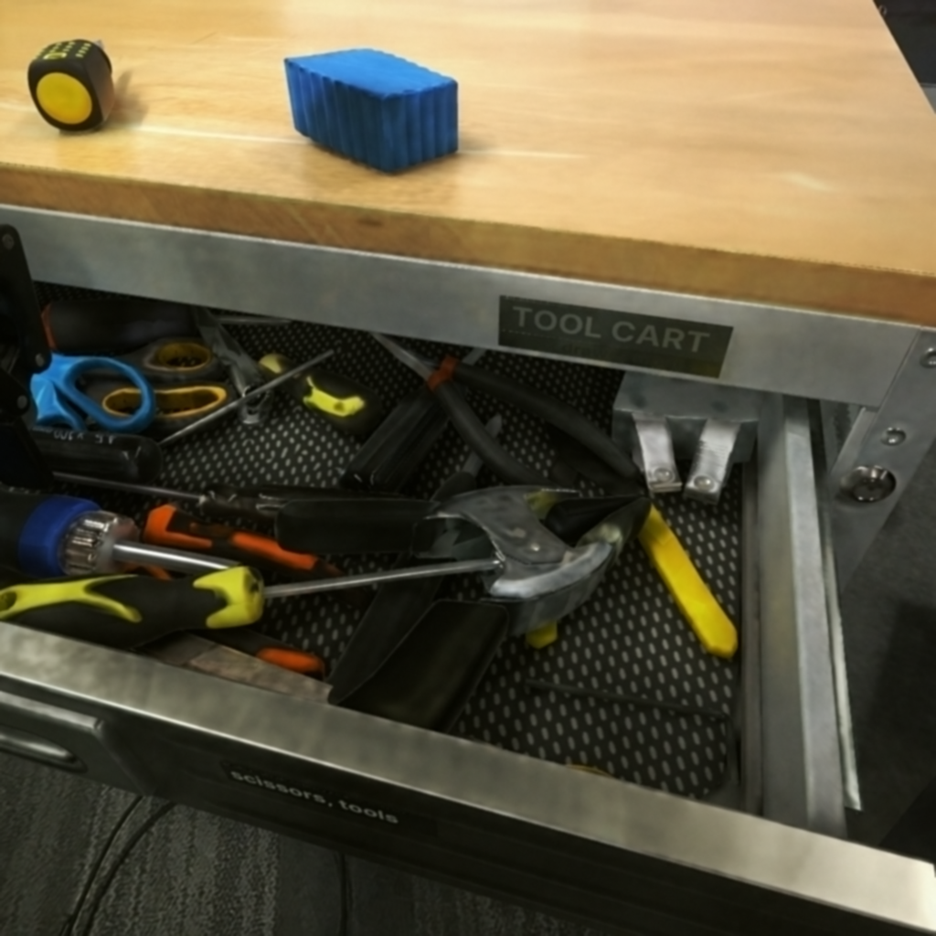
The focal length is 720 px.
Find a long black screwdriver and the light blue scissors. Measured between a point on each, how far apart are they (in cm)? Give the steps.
Long black screwdriver: at (142, 458), depth ≈ 31.9 cm
Light blue scissors: at (60, 383), depth ≈ 37.0 cm
Offset across the image ≈ 7.6 cm
Depth offset = 37.0 - 31.9 = 5.1 cm
Total distance = √(offset across the image² + depth offset²) = √(7.6² + 5.1²) = 9.2 cm
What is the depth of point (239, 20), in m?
0.501
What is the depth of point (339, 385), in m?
0.359
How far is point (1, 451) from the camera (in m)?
0.295
